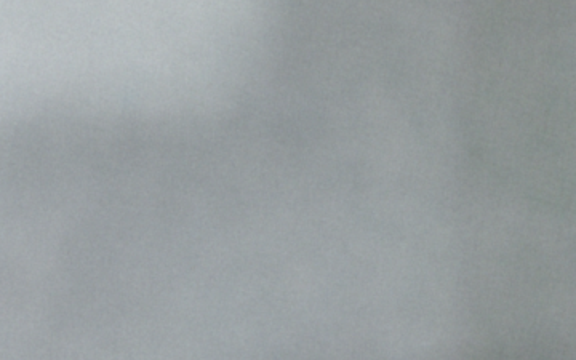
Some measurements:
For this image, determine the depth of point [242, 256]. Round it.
12 cm

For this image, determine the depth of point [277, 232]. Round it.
12 cm

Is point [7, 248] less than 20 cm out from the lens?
Yes

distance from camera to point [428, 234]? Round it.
11 cm

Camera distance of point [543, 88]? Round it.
11 cm

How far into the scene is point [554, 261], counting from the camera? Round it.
11 cm

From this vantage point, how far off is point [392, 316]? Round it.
12 cm

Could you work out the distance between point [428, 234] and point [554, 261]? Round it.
2 cm

